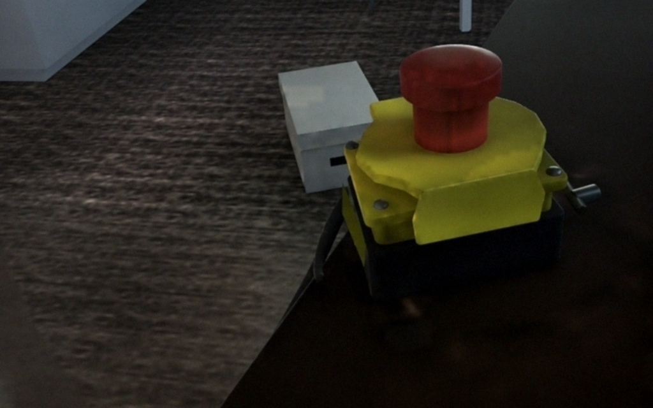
Prompt: Tell me which of the spot at pixel x=493, y=301 and the spot at pixel x=652, y=196 is more distant from the lens.
Response: It's the spot at pixel x=652, y=196.

Prompt: Quick one: depth of the stop button near x=490, y=177?
Response: Its depth is about 10.4 inches.

Prompt: From the camera, how far is the spot at pixel x=557, y=362?
Response: The spot at pixel x=557, y=362 sits about 10.2 inches away.

Prompt: Tell me the distance between the stop button near x=490, y=177 and the spot at pixel x=557, y=362.
Response: It's about 2.8 inches.

Prompt: How much distance separates the camera from the spot at pixel x=322, y=386?
Response: Its depth is about 10.3 inches.

